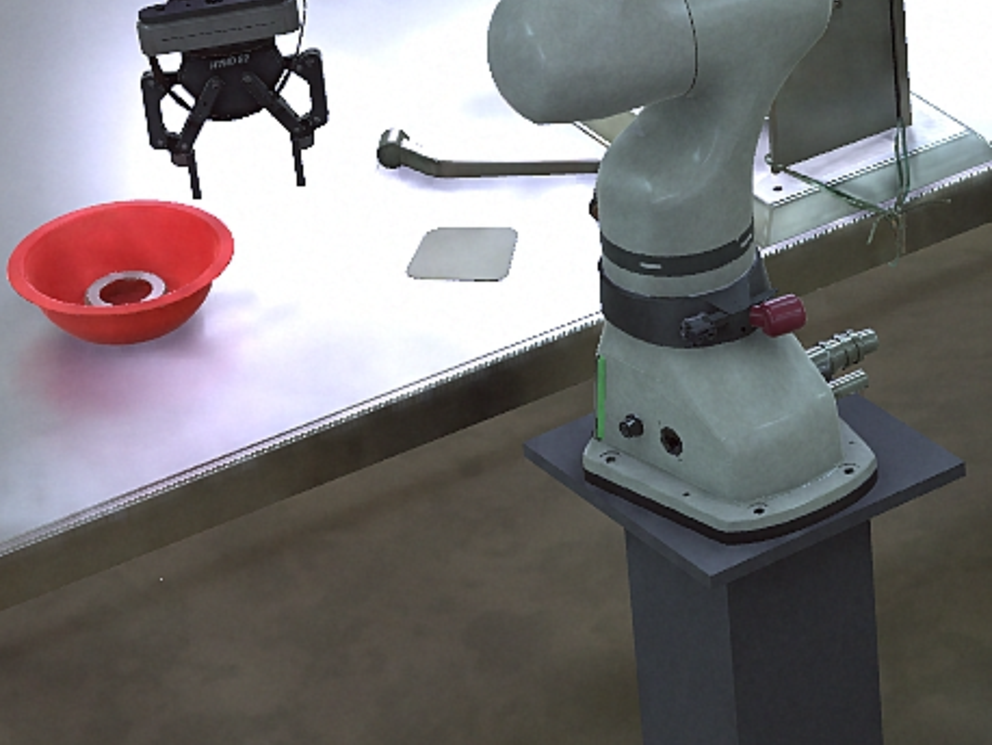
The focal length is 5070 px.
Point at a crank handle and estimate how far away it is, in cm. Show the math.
Pixel: (406, 154)
Edges: (379, 147), (568, 175)
Size in the image = √((568 - 379)² + (175 - 147)²) = 191 px
True size ≈ 15.9 cm
Distance = focal length · true size / size in the image = 5070 · 15.9 / 191 = 422.1 cm
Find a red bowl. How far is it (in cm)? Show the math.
Pixel: (98, 232)
Edges: (13, 286), (231, 259)
Size in the image = √((231 - 13)² + (286 - 259)²) = 220 px
True size ≈ 17.1 cm
Distance = focal length · true size / size in the image = 5070 · 17.1 / 220 = 394.1 cm
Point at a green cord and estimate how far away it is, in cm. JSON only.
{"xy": [876, 208], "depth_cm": 398.1}
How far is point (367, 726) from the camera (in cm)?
485.9
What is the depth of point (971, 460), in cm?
514.8
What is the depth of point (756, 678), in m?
3.715
